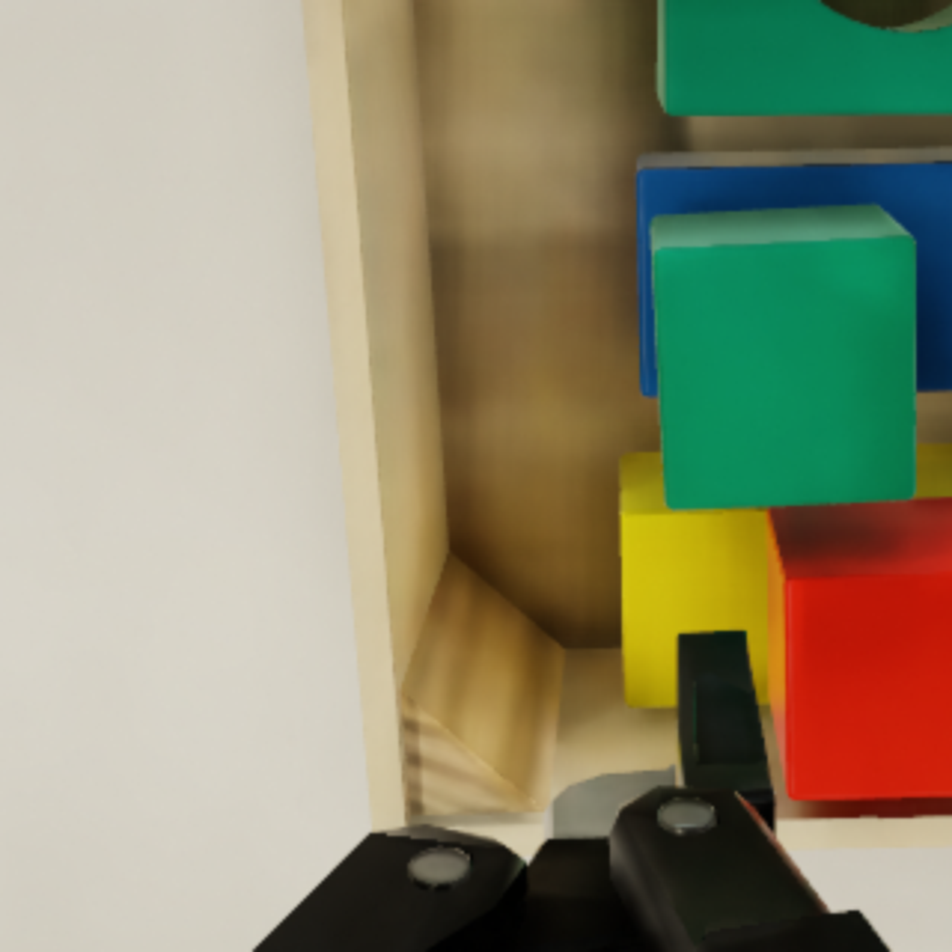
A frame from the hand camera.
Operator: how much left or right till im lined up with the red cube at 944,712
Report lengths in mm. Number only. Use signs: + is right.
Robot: 6
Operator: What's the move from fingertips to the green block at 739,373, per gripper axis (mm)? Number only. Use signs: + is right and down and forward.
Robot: [-19, -31, 20]
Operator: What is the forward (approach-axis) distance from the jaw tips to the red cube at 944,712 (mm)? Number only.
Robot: 19
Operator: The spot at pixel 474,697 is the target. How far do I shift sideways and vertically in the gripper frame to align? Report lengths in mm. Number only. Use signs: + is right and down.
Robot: [-52, 16]
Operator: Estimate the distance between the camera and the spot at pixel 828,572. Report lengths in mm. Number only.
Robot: 188
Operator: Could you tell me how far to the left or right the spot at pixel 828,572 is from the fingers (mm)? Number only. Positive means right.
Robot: -8
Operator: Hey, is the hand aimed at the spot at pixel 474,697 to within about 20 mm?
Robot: Nope.
